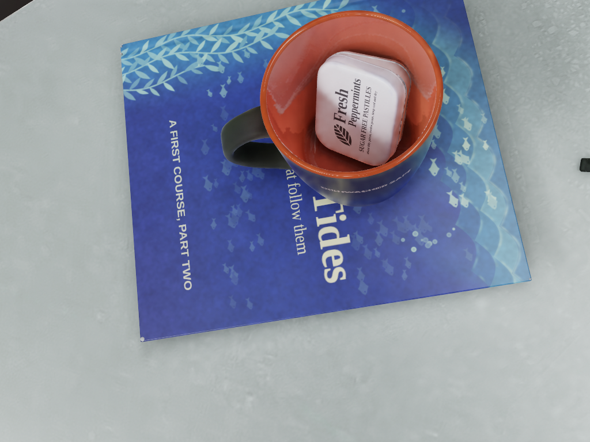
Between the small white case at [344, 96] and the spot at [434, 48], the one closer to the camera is the small white case at [344, 96].
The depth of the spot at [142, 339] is 36.2 centimeters.
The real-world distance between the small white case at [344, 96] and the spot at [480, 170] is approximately 9.8 centimeters.
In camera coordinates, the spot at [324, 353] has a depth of 37.6 centimeters.
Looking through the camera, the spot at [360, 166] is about 35.4 centimeters away.
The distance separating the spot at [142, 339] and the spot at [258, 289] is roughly 7.8 centimeters.
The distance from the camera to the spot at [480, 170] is 35.4 centimeters.
